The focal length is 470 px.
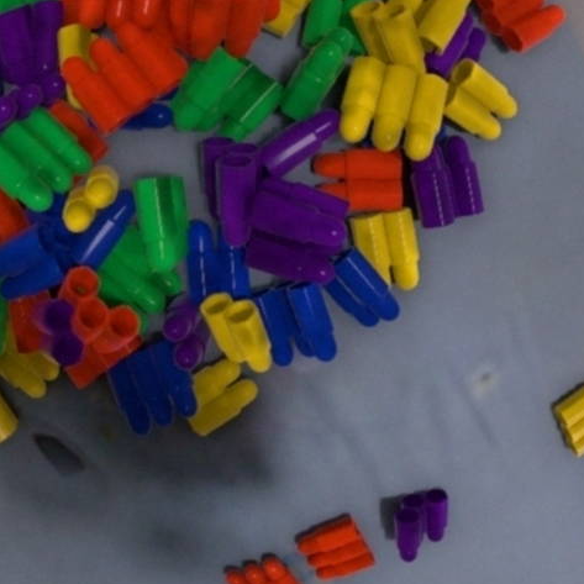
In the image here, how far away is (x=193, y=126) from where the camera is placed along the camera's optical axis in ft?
0.628

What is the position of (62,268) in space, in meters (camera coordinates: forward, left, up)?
(0.196, 0.104, 0.012)

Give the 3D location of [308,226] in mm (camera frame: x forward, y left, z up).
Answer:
(181, -6, 25)

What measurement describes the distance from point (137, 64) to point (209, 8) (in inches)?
1.73

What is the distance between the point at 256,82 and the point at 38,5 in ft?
0.358

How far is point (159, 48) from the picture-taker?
178 millimetres

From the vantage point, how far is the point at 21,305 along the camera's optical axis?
19.7cm

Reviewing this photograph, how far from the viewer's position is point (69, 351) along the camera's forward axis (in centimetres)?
19.6

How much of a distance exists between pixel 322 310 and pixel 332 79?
0.098 meters

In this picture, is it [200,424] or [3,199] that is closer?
[3,199]

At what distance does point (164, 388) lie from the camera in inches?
8.49

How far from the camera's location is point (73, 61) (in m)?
0.164

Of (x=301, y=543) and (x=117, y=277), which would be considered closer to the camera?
(x=117, y=277)

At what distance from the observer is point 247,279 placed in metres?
0.215

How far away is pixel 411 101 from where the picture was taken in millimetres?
184

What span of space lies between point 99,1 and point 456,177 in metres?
0.178
